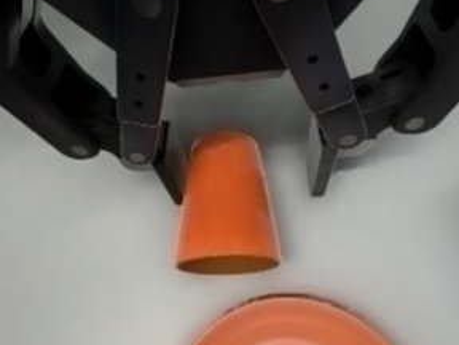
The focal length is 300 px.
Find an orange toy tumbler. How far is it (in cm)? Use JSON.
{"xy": [227, 240], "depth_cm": 10.0}
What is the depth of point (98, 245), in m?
0.146
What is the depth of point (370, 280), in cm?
12.8
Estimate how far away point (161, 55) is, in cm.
6.7
